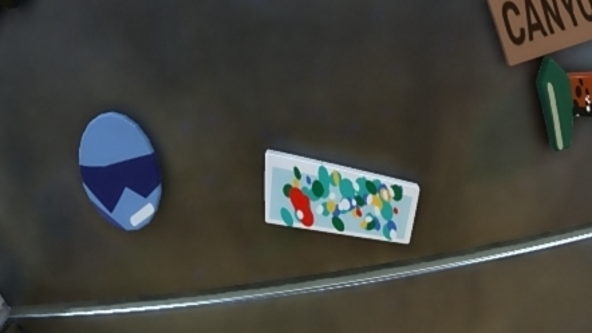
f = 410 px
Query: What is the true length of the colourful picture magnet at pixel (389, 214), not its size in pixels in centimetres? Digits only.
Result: 9.1
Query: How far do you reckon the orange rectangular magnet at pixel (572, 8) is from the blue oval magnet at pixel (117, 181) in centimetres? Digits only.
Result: 28.9
